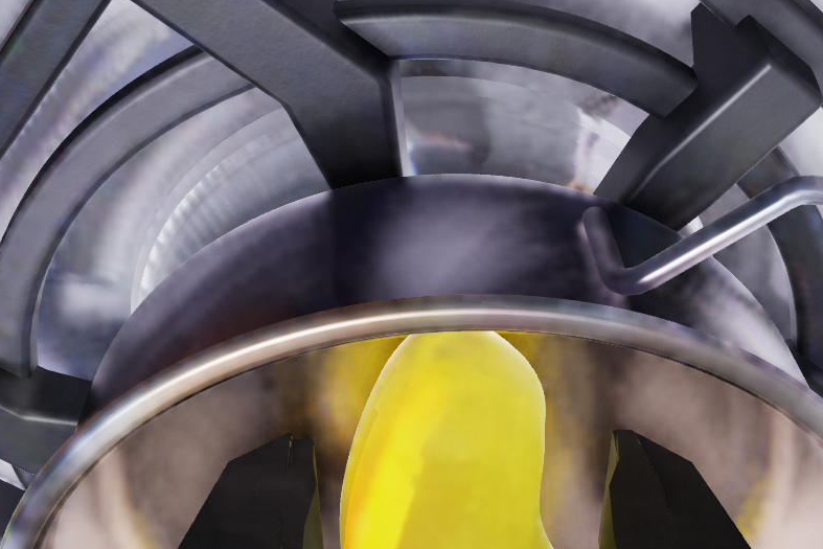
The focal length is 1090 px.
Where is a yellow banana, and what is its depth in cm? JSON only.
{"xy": [446, 488], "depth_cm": 11.4}
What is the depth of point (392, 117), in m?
0.115
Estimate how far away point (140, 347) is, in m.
0.106
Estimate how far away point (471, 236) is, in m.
0.100
